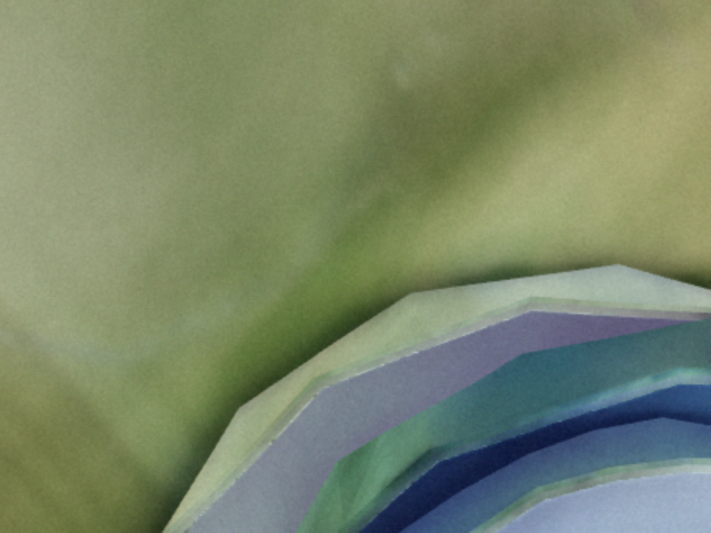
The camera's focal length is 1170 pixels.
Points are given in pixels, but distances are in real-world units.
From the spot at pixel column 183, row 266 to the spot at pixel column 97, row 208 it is 1.5 centimetres.
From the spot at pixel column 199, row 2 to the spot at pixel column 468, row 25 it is 3.8 centimetres.
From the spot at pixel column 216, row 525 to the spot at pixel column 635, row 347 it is 7.4 centimetres.
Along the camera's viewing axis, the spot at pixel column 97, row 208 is 17.3 centimetres out.
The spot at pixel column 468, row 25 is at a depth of 16.6 centimetres.
